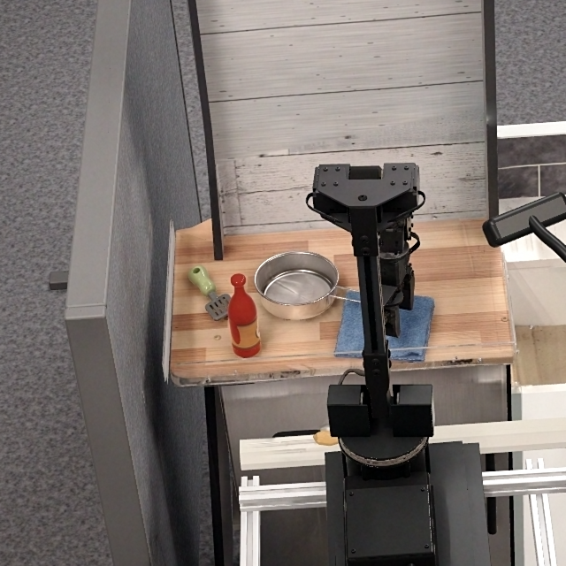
**In this image, is the red sauce bottle located at (246, 311) narrower than 0.18 feet?**
yes

**Give me the depth of the silver pan located at (296, 289). Answer in feet.**
8.7

**So how far is the silver pan located at (296, 289) from the red sauce bottle located at (246, 311) in feet?**
0.5

